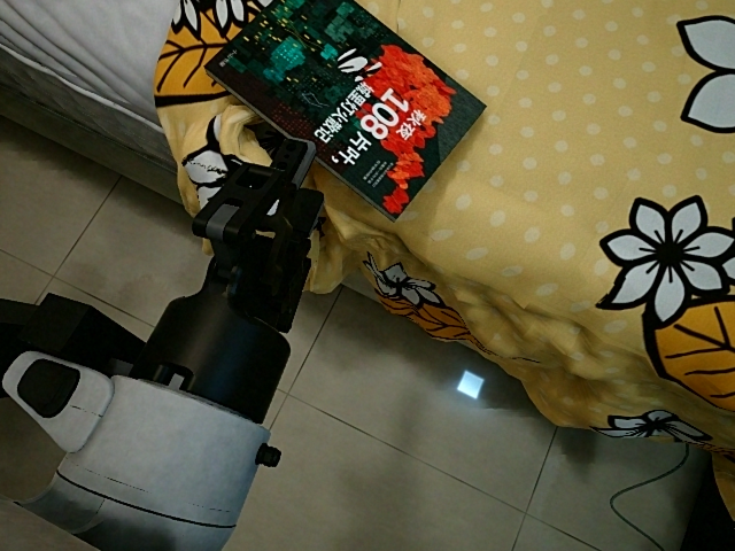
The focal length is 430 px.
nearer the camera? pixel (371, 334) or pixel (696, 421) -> pixel (696, 421)
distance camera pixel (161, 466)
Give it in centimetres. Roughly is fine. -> 18
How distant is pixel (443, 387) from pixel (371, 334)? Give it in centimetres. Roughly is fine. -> 21
